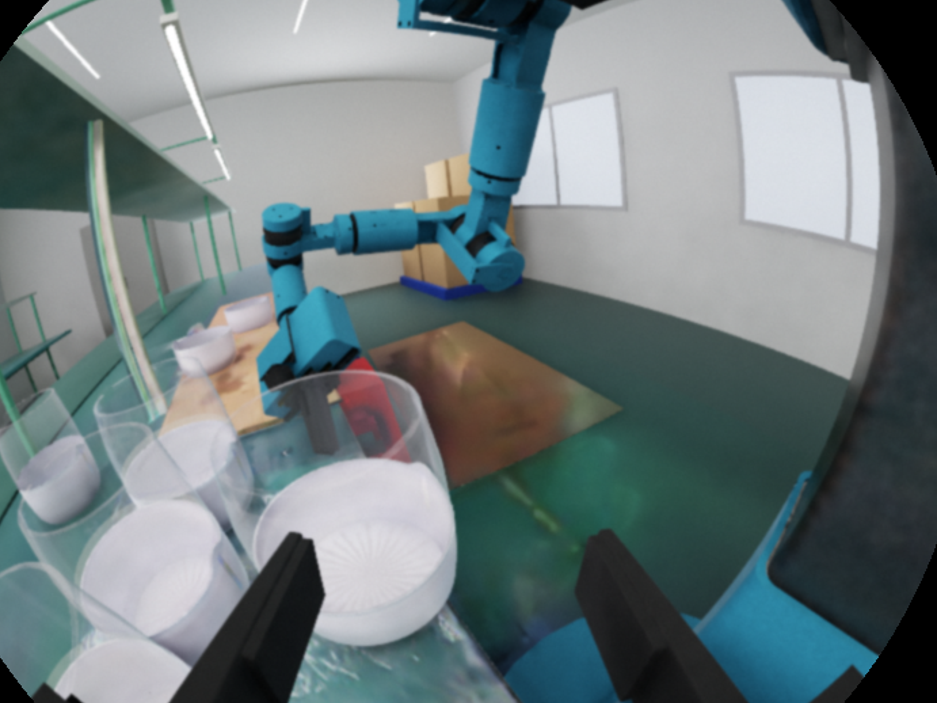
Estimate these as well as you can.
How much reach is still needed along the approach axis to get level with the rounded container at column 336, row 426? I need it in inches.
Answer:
Roughly 8.7 inches.
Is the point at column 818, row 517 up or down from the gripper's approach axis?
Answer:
Down.
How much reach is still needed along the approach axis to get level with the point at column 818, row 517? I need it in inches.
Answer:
Roughly 0.5 inches.
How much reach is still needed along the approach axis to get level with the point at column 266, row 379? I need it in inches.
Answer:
Roughly 10.2 inches.
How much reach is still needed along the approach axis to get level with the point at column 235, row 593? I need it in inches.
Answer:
Roughly 4.4 inches.
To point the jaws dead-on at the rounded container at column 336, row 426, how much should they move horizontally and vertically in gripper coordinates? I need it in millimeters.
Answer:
Left by 94 millimeters, down by 40 millimeters.
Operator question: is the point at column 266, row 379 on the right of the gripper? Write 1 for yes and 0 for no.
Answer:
0
